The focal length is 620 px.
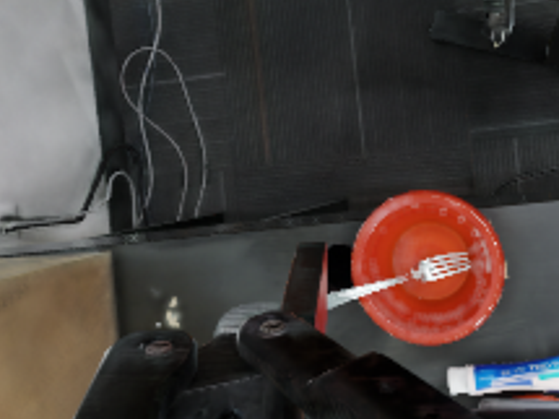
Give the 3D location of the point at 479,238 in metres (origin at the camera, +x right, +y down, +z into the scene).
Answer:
(0.232, 0.031, 0.669)

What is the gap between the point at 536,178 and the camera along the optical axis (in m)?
1.351

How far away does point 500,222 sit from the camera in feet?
2.284

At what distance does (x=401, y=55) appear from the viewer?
4.735 feet

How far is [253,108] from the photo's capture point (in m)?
1.594

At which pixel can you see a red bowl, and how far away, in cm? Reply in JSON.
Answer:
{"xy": [464, 297], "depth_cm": 70.3}

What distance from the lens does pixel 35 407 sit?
2.447 feet

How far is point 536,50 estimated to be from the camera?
4.148 ft

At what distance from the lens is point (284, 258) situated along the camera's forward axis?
0.798 meters

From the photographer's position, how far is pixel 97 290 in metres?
0.853
